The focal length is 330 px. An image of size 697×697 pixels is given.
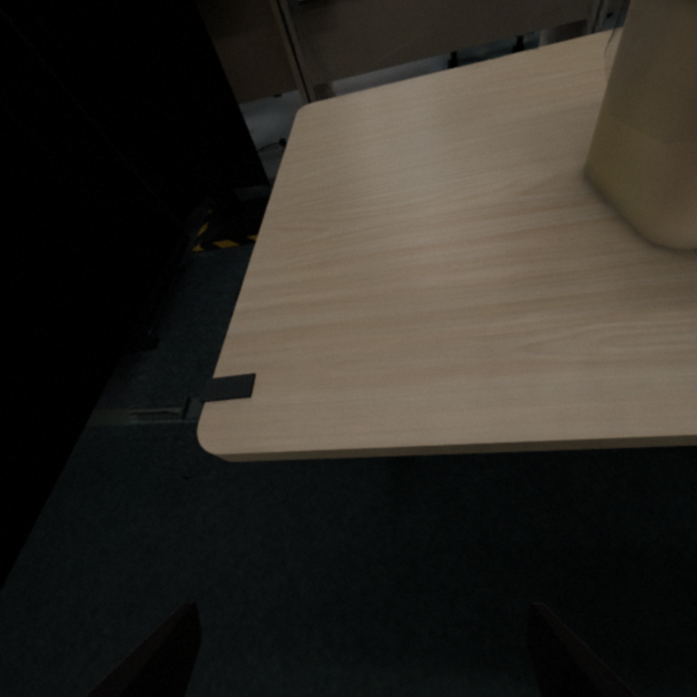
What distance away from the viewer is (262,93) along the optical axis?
1504 mm

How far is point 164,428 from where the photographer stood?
1.041 meters

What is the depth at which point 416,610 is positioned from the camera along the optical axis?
641 mm

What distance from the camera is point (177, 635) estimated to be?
0.271 feet

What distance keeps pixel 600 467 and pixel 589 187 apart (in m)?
0.651

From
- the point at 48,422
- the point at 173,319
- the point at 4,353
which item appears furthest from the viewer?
the point at 173,319

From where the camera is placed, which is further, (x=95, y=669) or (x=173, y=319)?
(x=173, y=319)

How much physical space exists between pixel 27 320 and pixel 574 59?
138.9cm

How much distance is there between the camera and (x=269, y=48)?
136.6 cm

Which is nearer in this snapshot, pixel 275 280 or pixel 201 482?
pixel 275 280

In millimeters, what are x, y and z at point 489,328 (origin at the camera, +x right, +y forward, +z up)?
(107, 238, 15)

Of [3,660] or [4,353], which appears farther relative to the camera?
[4,353]

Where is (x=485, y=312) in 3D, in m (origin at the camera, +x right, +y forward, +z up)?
(0.108, 0.246, 0.028)

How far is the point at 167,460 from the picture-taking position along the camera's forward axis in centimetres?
97.6

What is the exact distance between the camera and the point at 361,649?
2.081 feet

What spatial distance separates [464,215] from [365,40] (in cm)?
151.5

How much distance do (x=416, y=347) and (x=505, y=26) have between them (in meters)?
1.719

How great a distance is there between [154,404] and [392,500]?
0.825 metres

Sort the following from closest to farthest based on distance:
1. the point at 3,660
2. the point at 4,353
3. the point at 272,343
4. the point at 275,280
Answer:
the point at 272,343 < the point at 275,280 < the point at 3,660 < the point at 4,353

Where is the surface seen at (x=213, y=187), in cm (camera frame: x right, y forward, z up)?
(-59.6, 148.7, 72.4)

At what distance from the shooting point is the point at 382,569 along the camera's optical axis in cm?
69.3

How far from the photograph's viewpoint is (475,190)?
12.90 inches

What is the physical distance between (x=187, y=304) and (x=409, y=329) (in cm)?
129.8
